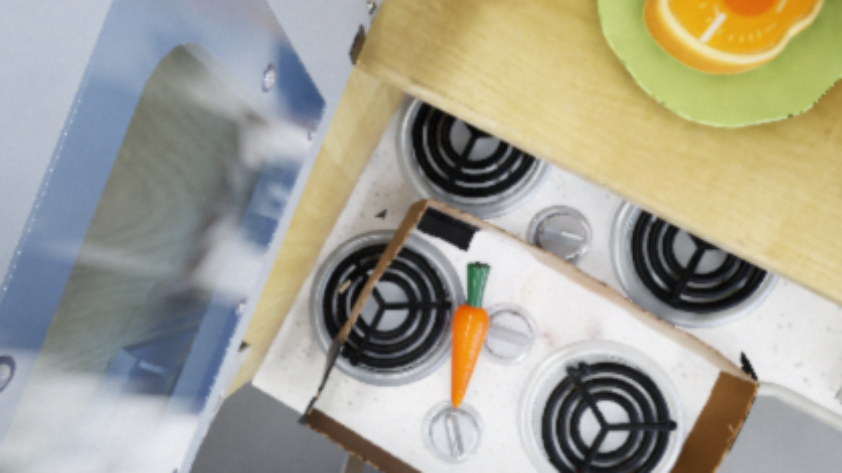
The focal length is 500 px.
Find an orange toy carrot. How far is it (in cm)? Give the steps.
Location: (466, 319)
Edge pixels: (456, 408), (481, 261)
Size in the image = √((481 − 456)² + (408 − 261)²) = 149 px
Actual size ≈ 12.7 cm
Distance = focal length × actual size / size in the image = 500 × 12.7 / 149 = 42.6 cm
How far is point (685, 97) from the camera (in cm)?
19.2
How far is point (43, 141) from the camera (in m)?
0.07
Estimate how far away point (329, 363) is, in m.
0.41
